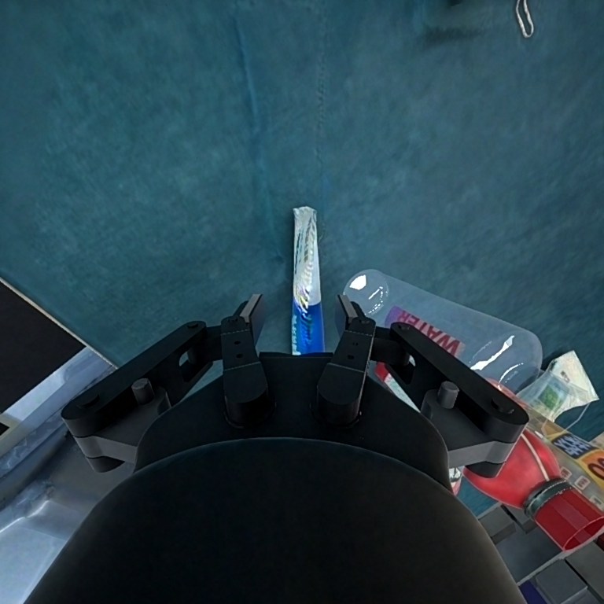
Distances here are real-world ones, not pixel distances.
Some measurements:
Straight-line distance, the spot at 249,312 to the spot at 57,97: 19.5 cm.
Straight-line distance, the spot at 64,494 to the spot at 185,274: 28.2 cm.
Straight-line distance, the spot at 147,566 to the spot at 12,327: 39.5 cm.
The spot at 249,312 has a depth from the camera of 12.5 cm.
The depth at the spot at 57,97 is 14.5 cm.
The spot at 12,327 appears at a camera distance of 25.2 cm.
For the spot at 147,566 versus the spot at 124,327, the deeper object is the spot at 124,327.
